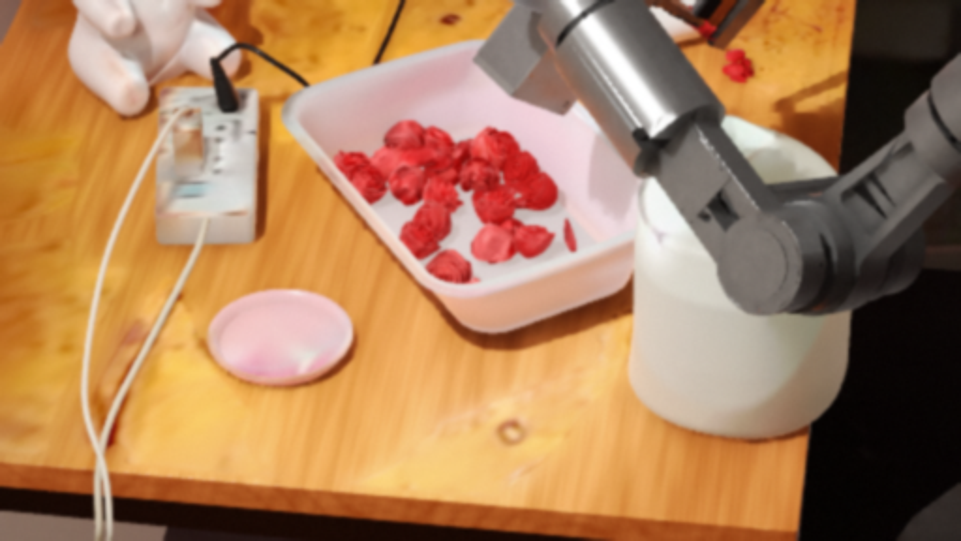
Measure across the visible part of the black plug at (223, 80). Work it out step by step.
True size ≈ 4.0 cm
Endpoints: (220, 62), (230, 112)
Size in the image = sqrt((230 - 220)^2 + (112 - 62)^2) = 51 px
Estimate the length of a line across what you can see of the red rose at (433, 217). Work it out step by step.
True size ≈ 3.0 cm
Endpoints: (419, 206), (450, 231)
Size in the image = sqrt((450 - 419)^2 + (231 - 206)^2) = 40 px
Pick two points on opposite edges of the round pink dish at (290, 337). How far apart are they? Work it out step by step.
True size ≈ 10.6 cm
Endpoints: (206, 337), (352, 337)
Size in the image = 352 - 206 = 146 px
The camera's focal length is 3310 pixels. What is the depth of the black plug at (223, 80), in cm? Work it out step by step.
Distance = focal length * true size / size in the image = 3310 * 4.0 / 51 = 259.6 cm
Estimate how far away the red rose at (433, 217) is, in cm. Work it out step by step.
Distance = focal length * true size / size in the image = 3310 * 3.0 / 40 = 248.2 cm
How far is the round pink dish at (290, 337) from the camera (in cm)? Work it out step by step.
Distance = focal length * true size / size in the image = 3310 * 10.6 / 146 = 240.3 cm
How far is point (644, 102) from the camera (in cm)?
207.2
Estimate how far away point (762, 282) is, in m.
2.047
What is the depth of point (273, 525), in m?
2.395
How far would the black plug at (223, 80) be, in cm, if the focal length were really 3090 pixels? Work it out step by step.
Distance = focal length * true size / size in the image = 3090 * 4.0 / 51 = 242.4 cm
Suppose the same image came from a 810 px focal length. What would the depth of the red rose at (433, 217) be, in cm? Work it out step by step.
Distance = focal length * true size / size in the image = 810 * 3.0 / 40 = 60.8 cm
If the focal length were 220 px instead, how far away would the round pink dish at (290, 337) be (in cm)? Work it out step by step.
Distance = focal length * true size / size in the image = 220 * 10.6 / 146 = 16.0 cm
